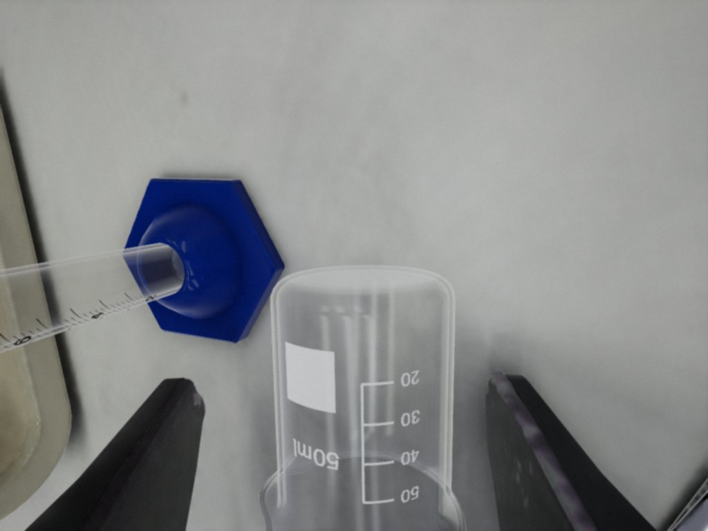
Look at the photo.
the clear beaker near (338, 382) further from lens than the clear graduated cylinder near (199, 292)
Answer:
no
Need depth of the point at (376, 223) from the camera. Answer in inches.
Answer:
4.3
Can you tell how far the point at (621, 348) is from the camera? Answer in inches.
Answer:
3.8
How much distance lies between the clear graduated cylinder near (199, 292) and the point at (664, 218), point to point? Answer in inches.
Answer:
4.7
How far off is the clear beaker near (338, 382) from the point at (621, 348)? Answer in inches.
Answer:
2.8
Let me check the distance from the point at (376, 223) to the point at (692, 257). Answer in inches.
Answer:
2.9
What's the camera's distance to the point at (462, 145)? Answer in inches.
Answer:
3.9
